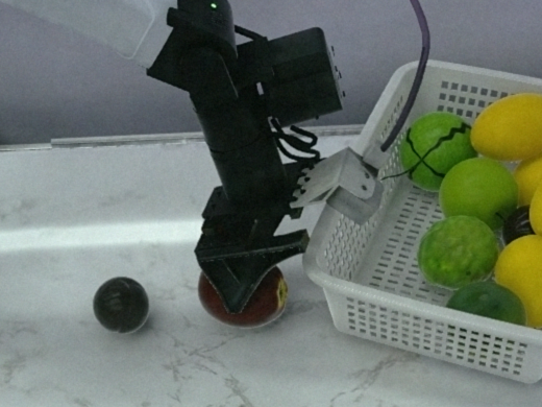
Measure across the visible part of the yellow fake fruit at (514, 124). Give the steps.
Physical size ~ 6.4 cm
Edges: (502, 99), (530, 156)
Apparent size = sqrt((530 - 502)**2 + (156 - 99)**2) = 64 px
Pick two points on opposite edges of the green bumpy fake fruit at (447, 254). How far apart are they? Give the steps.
Physical size ~ 7.8 cm
Edges: (417, 265), (497, 238)
Apparent size = sqrt((497 - 417)**2 + (265 - 238)**2) = 84 px
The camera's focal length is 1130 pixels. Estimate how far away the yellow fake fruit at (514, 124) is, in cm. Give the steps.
Depth = focal length * physical size / apparent size = 1130 * 6.4 / 64 = 113.0 cm
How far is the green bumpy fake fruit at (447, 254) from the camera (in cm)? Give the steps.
Depth = focal length * physical size / apparent size = 1130 * 7.8 / 84 = 104.9 cm
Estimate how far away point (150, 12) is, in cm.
86.2
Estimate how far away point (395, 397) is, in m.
1.038
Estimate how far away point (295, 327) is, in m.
1.104
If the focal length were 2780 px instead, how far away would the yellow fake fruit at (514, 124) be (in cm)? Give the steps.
Depth = focal length * physical size / apparent size = 2780 * 6.4 / 64 = 278.0 cm
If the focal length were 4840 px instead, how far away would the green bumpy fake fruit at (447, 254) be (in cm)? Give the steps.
Depth = focal length * physical size / apparent size = 4840 * 7.8 / 84 = 449.4 cm
